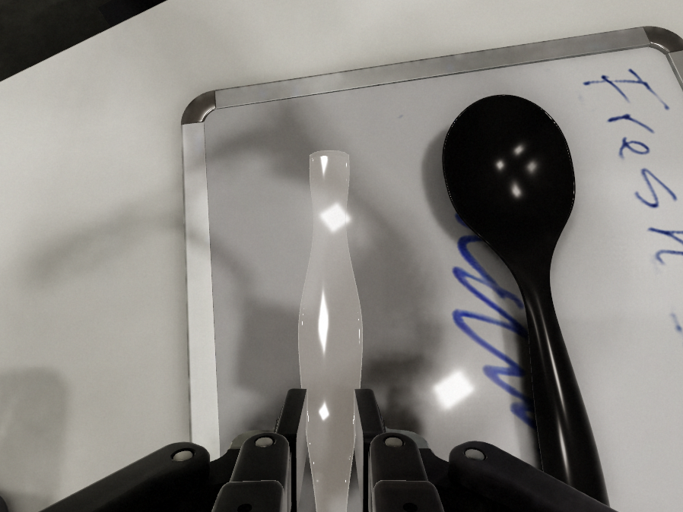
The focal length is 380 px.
<question>Which way must you shift to be aligned with the black spoon at 500,137: left or right?
Options: right | left</question>
<answer>right</answer>
<question>Looking at the wrist camera feed, what's the up/down separation between the black spoon at 500,137 and the gripper's pointing line?
Options: down: 11.4cm | up: 11.4cm</question>
<answer>up: 11.4cm</answer>
<question>What is the remaining forward travel for the fingers to reach the black spoon at 500,137?
Options: 2.3cm | 8.3cm | 4.3cm | 1.2cm</question>
<answer>4.3cm</answer>
